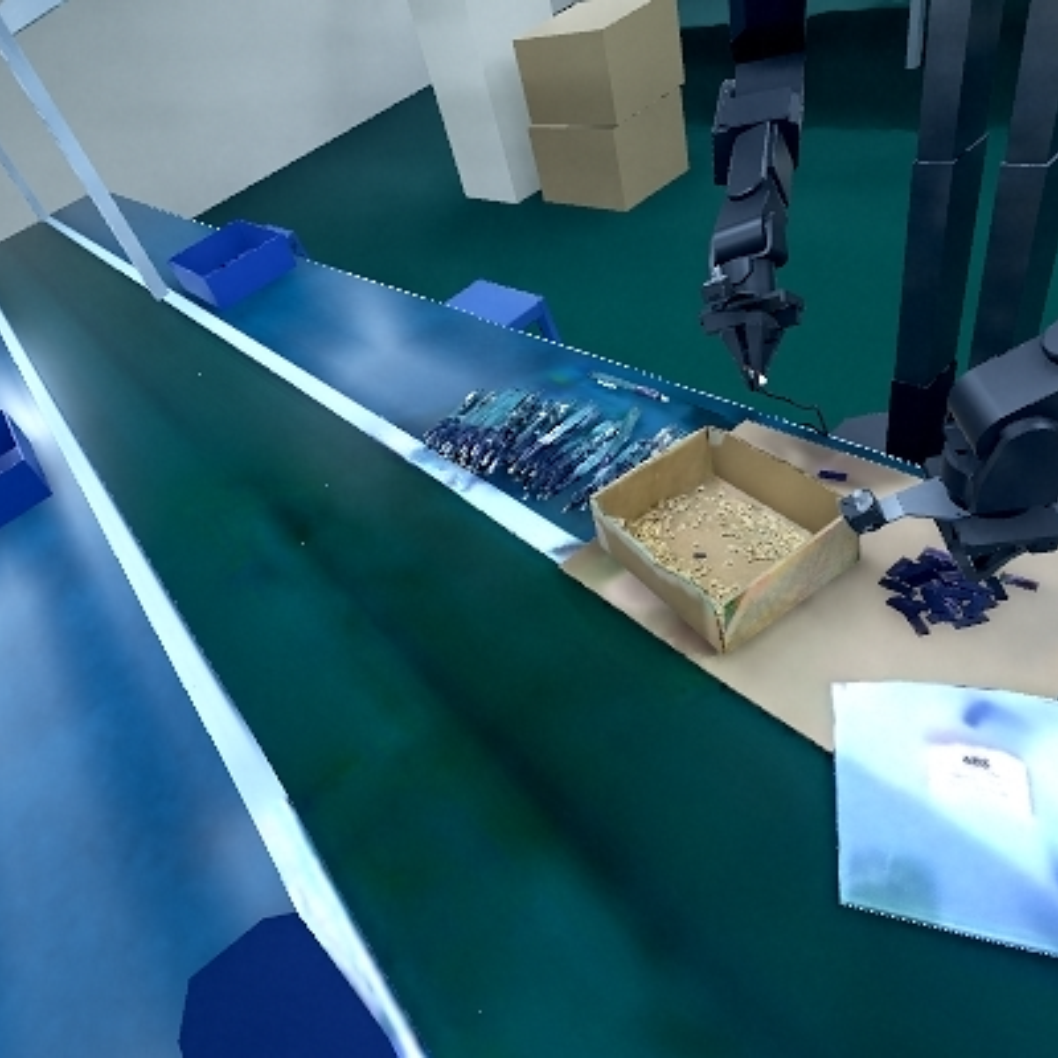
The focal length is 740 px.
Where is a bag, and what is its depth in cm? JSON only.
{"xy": [929, 763], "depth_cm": 57.2}
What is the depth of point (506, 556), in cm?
91.2
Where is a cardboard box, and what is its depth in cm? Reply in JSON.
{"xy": [760, 498], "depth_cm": 82.2}
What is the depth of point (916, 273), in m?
0.975
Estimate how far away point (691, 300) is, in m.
2.551
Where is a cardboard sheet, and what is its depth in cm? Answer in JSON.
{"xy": [778, 657], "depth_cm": 68.8}
